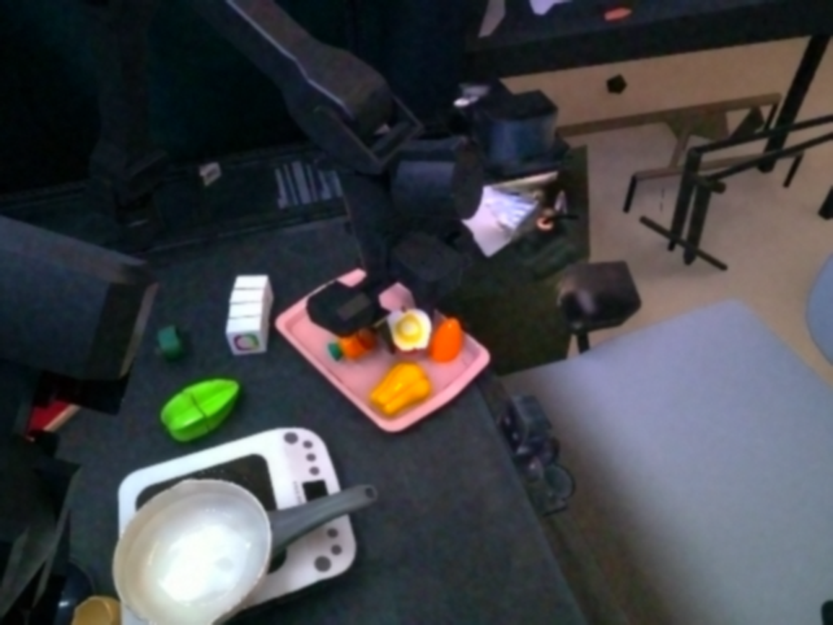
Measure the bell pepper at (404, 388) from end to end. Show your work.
Actual size ≈ 5.6 cm
Edge pixels: (383, 409), (422, 371)
Size in pixels = sqrt((422 - 383)^2 + (409 - 371)^2) = 54 px
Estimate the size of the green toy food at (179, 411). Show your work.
Actual size ≈ 4.7 cm
Edge pixels: (174, 395), (189, 439)
Size in pixels = sqrt((189 - 174)^2 + (439 - 395)^2) = 46 px
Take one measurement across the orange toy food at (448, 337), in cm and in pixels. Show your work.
Actual size ≈ 4.9 cm
Edge pixels: (437, 361), (457, 320)
Size in pixels = sqrt((457 - 437)^2 + (361 - 320)^2) = 46 px
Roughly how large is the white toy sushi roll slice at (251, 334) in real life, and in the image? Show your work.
Actual size ≈ 4.1 cm
Edge pixels: (227, 337), (266, 333)
Size in pixels = sqrt((266 - 227)^2 + (337 - 333)^2) = 39 px
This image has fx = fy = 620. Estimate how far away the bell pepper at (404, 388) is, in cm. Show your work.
Depth = focal length * actual size / size in pixels = 620 * 5.6 / 54 = 64.3 cm
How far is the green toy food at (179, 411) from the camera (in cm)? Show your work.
Depth = focal length * actual size / size in pixels = 620 * 4.7 / 46 = 63.3 cm
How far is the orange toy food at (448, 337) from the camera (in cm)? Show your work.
Depth = focal length * actual size / size in pixels = 620 * 4.9 / 46 = 66.0 cm
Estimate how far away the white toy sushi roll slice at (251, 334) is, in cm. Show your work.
Depth = focal length * actual size / size in pixels = 620 * 4.1 / 39 = 65.2 cm
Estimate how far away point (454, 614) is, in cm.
49.6
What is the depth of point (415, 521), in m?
0.55
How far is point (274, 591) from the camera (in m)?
0.48
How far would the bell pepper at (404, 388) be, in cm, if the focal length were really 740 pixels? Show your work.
Depth = focal length * actual size / size in pixels = 740 * 5.6 / 54 = 76.7 cm
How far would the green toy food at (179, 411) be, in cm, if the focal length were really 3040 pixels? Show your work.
Depth = focal length * actual size / size in pixels = 3040 * 4.7 / 46 = 310.6 cm
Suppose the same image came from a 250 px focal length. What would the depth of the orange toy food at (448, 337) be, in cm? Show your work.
Depth = focal length * actual size / size in pixels = 250 * 4.9 / 46 = 26.6 cm
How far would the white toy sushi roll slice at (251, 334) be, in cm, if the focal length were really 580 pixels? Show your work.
Depth = focal length * actual size / size in pixels = 580 * 4.1 / 39 = 61.0 cm
